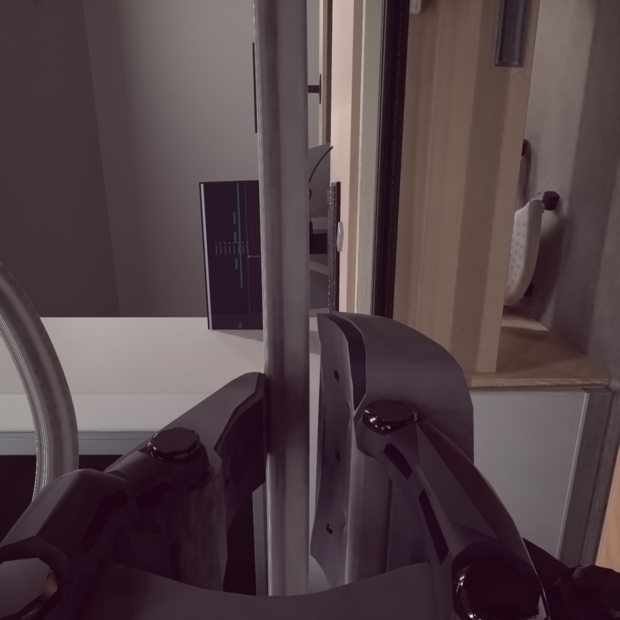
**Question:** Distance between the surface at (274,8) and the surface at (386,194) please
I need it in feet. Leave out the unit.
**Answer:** 3.0

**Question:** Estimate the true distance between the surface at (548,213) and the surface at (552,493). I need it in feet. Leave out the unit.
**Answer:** 3.0

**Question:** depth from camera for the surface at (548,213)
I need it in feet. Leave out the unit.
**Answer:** 6.0

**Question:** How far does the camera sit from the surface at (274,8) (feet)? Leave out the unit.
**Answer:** 0.3

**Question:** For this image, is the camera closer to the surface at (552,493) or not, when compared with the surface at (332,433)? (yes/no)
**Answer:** no

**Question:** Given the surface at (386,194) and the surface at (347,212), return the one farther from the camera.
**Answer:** surface at (347,212)

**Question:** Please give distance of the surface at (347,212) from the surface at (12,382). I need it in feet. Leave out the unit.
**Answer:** 3.4

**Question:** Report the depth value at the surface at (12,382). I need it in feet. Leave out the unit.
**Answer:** 4.9

